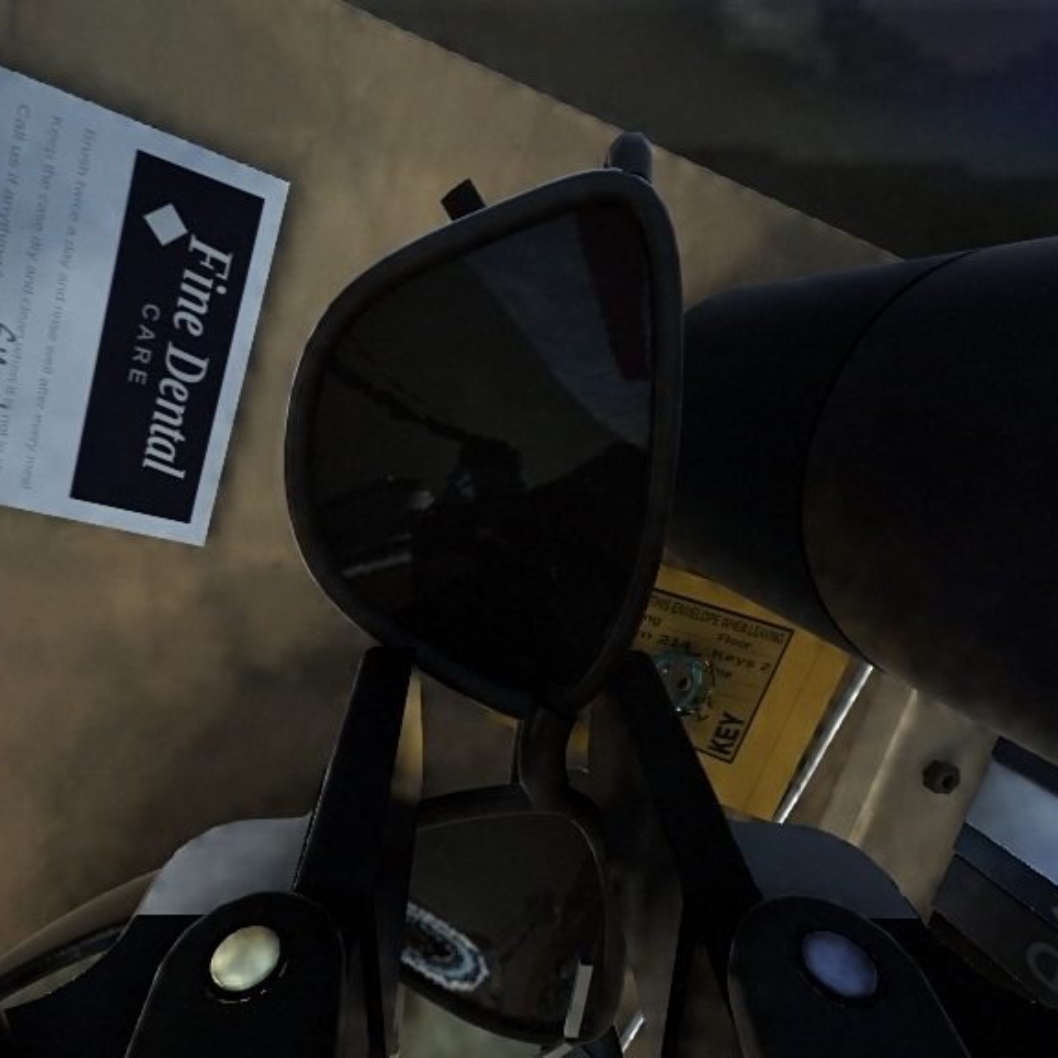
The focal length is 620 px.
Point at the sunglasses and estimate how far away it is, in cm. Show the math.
Position in the image: (517, 355)
Edges: (307, 567), (650, 601)
Size in the image = √((650 - 307)² + (601 - 567)²) = 345 px
True size ≈ 4.3 cm
Distance = focal length × true size / size in the image = 620 × 4.3 / 345 = 7.7 cm
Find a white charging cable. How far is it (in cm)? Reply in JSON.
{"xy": [836, 719], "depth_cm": 24.6}
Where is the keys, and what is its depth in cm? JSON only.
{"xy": [686, 665], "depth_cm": 21.4}
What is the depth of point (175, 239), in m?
0.147
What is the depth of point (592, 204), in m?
0.068
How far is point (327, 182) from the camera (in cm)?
15.4
